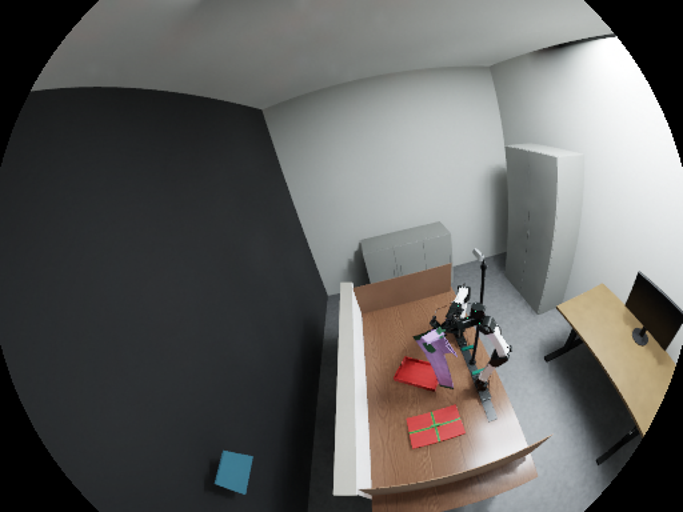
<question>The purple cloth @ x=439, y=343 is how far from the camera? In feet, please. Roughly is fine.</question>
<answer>4</answer>
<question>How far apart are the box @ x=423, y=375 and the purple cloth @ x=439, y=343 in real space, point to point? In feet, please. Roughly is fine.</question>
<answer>2</answer>
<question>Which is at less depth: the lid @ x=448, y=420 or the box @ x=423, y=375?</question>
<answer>lid</answer>
